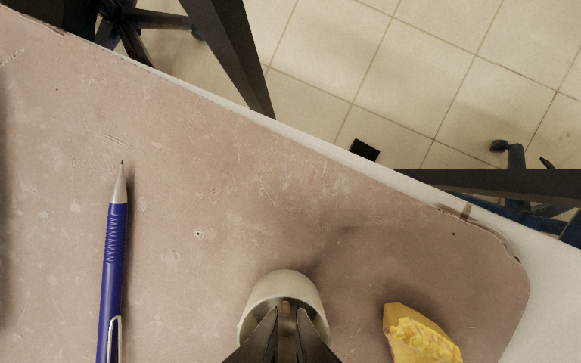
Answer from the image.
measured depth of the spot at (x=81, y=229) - 11 cm
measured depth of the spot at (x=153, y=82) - 10 cm
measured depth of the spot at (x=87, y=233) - 11 cm
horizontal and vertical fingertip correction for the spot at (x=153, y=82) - 7 cm to the left, 13 cm up
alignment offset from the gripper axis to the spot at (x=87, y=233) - 12 cm to the left, 5 cm up
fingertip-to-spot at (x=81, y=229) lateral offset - 12 cm to the left
